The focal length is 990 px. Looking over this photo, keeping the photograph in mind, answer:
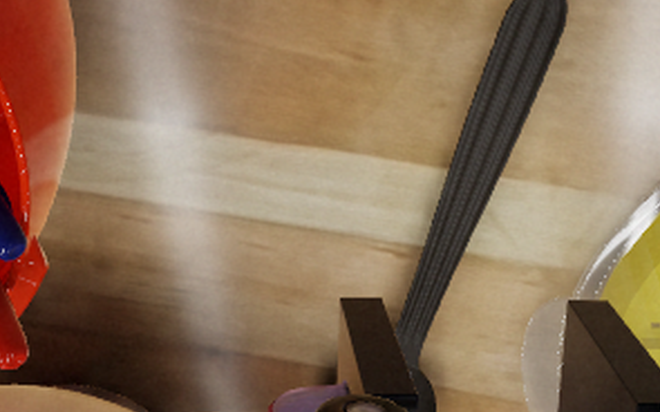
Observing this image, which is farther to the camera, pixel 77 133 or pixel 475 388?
pixel 475 388

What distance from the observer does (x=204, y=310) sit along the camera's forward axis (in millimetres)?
304

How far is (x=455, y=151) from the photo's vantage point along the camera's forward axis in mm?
258

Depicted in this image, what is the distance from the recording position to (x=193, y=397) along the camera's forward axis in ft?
1.069

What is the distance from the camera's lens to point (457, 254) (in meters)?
0.274

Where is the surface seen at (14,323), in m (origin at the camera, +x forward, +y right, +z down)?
(0.185, -0.059, 0.022)

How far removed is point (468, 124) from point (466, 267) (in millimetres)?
49

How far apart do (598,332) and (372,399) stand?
46mm

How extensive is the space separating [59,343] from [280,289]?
0.259ft

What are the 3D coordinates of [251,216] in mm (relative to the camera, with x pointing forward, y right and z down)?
(282, -22, 3)

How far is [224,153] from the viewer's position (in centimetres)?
27.1

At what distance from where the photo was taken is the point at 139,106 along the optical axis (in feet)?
0.869

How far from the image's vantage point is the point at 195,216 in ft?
0.931

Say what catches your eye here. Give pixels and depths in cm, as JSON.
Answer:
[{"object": "black spoon", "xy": [526, 66], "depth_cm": 24.4}]

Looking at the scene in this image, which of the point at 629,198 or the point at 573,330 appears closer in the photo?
the point at 573,330

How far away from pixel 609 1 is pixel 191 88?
106 mm

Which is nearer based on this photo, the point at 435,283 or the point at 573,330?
the point at 573,330

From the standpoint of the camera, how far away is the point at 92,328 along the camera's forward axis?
313 mm
